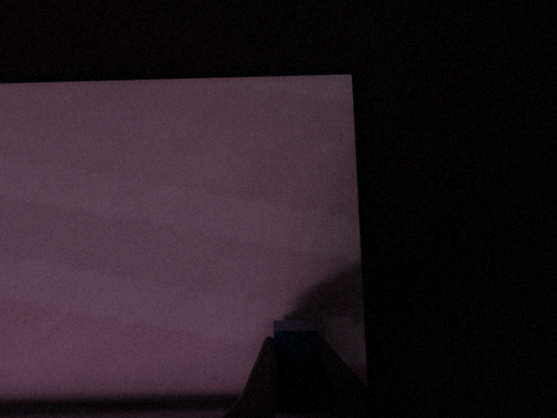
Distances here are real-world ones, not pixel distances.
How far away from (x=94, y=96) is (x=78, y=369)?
93mm

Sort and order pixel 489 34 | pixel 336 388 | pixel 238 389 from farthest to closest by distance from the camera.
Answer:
pixel 489 34, pixel 238 389, pixel 336 388

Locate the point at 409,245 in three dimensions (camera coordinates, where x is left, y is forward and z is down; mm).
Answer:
(-46, 146, 13)

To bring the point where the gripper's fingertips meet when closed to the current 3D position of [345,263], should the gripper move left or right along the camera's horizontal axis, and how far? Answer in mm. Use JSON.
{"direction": "right", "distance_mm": 19}

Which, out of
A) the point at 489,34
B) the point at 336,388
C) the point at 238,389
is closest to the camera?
the point at 336,388

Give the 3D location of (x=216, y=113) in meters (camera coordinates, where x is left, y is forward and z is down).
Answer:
(0.022, 0.142, -0.034)

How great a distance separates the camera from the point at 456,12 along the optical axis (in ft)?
0.510

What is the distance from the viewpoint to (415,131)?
15.0cm

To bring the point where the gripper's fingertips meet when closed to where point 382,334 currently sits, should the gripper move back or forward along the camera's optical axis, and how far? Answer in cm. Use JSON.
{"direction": "forward", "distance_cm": 2.3}

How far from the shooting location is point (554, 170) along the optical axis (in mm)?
150

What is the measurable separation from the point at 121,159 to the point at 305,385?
0.094 metres

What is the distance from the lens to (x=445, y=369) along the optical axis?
0.141 metres

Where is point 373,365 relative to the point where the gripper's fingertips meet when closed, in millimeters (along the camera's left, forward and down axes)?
(-29, 22, 14)

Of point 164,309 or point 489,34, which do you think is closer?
point 164,309

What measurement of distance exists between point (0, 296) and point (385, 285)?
131 mm

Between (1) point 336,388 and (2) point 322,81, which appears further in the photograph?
(2) point 322,81

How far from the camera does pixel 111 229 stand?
0.137m

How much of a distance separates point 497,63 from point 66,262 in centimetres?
17.1

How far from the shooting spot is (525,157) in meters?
0.150

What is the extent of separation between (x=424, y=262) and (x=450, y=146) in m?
0.043

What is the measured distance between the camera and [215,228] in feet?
0.452

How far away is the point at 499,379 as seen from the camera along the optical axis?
0.465 feet

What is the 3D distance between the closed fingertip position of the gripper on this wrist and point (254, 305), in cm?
2.2

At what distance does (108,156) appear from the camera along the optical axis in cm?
13.9

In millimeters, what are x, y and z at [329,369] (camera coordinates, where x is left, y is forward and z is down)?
(-11, 92, 36)

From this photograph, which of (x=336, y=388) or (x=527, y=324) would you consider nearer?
(x=336, y=388)

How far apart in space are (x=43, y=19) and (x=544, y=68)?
18.9 centimetres
